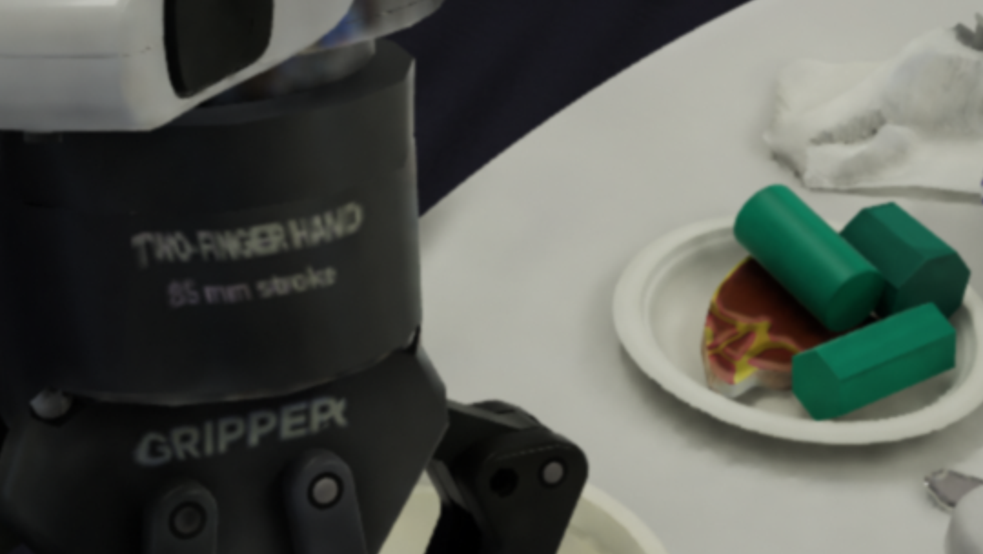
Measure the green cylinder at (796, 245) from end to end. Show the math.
Physical span ≈ 6.6 cm
Edges: (748, 198), (868, 315)
Span in the image = √((868 − 748)² + (315 − 198)²) = 168 px
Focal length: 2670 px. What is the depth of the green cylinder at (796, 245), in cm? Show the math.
Distance = focal length × physical span / span in the image = 2670 × 6.6 / 168 = 104.9 cm
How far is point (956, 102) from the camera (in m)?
1.180
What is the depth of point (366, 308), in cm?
43.7
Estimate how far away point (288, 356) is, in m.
0.429
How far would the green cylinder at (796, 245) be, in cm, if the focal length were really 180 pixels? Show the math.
Distance = focal length × physical span / span in the image = 180 × 6.6 / 168 = 7.1 cm
